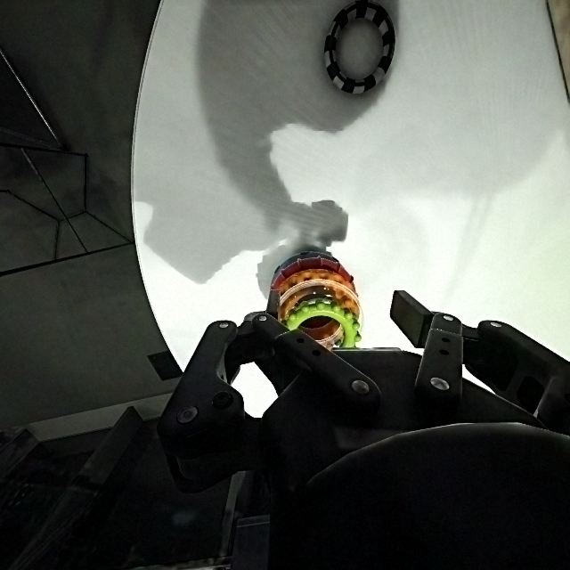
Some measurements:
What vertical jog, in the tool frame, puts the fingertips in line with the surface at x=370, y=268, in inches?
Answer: down: 0.6 inches
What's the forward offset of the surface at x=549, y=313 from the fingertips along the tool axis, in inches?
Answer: 4.6 inches
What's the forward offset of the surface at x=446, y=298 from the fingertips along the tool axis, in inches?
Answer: 4.5 inches
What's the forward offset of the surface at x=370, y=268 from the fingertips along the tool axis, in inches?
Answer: 4.4 inches
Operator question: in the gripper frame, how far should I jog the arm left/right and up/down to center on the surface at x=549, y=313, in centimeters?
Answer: right: 31.9 centimeters, then down: 8.1 centimeters
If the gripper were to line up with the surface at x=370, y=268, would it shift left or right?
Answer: right
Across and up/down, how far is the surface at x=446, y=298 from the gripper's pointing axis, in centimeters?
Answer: right: 17.3 centimeters, then down: 5.8 centimeters
